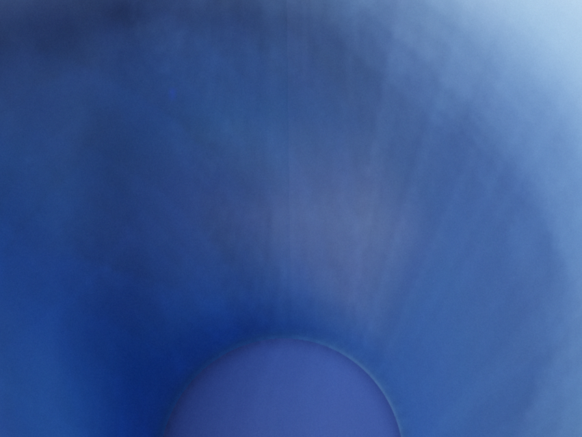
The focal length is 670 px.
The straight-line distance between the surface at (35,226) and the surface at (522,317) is 7cm.
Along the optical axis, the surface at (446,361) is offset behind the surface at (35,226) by 2cm.
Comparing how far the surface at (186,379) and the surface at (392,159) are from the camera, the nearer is the surface at (392,159).
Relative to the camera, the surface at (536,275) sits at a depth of 8cm.
